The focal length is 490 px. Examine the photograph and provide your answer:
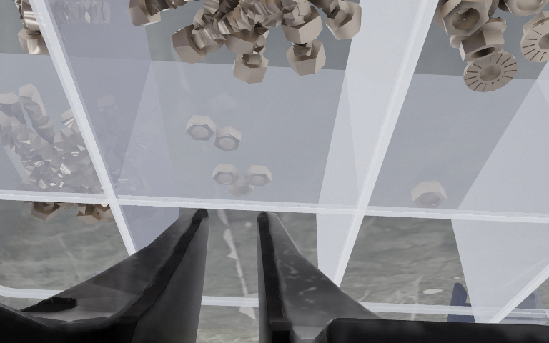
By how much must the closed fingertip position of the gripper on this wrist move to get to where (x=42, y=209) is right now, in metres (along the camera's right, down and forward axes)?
(-0.059, 0.001, 0.006)

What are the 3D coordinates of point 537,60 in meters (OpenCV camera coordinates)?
(0.058, -0.024, 0.107)

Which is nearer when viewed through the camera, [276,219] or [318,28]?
[318,28]

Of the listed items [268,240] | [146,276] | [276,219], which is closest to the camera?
[146,276]

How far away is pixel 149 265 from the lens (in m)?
0.094

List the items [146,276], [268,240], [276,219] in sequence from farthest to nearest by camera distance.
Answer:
[276,219] → [268,240] → [146,276]

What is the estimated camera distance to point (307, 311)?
7.6 cm

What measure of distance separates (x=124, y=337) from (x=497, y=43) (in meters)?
0.088

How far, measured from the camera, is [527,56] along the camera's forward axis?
106 mm

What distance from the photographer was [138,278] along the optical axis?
8.7cm

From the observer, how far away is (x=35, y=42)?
0.341 ft

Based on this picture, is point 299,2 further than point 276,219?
No

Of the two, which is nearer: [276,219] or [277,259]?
[277,259]

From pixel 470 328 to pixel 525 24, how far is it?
9.2 cm

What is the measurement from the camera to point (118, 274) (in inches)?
3.50

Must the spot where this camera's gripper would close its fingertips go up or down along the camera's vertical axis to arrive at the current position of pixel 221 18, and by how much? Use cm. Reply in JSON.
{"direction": "up", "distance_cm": 4.1}

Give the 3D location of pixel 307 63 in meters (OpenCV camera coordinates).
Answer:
(0.007, -0.022, 0.100)

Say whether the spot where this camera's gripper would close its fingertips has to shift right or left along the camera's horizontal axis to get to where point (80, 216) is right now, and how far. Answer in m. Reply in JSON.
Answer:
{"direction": "left", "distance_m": 0.049}

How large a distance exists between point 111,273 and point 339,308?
4.2 cm

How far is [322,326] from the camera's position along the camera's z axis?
0.221 feet

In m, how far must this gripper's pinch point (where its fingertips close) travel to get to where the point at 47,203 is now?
0.057

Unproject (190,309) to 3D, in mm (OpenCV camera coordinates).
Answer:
(-20, 33, 118)

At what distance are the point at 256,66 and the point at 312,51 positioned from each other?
0.041ft

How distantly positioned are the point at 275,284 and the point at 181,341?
0.031 metres

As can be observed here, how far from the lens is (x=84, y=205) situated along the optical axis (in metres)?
0.150

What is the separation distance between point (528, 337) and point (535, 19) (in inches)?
3.54

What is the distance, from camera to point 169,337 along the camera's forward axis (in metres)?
0.092
